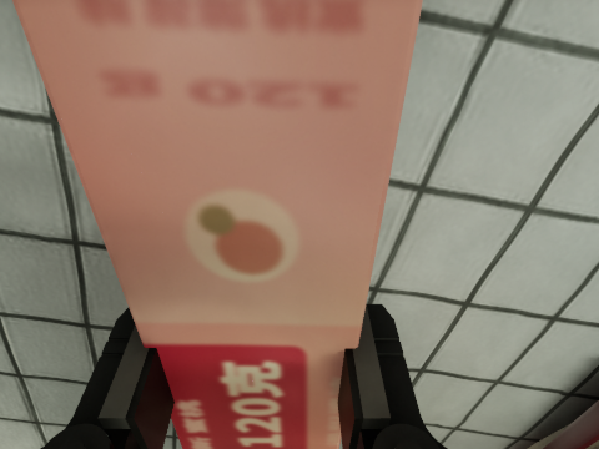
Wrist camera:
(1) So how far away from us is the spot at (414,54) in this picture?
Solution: 0.104 metres from the camera.
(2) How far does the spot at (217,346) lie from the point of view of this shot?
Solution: Approximately 0.084 metres.
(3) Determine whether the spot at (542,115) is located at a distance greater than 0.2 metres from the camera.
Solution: No
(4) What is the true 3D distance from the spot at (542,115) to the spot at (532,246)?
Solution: Looks like 0.050 metres.
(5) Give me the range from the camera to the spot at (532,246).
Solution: About 0.143 metres.
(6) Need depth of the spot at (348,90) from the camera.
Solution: Its depth is about 0.052 metres.
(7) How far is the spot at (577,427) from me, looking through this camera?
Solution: It's about 0.203 metres away.
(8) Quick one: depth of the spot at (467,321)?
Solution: Depth: 0.168 metres.
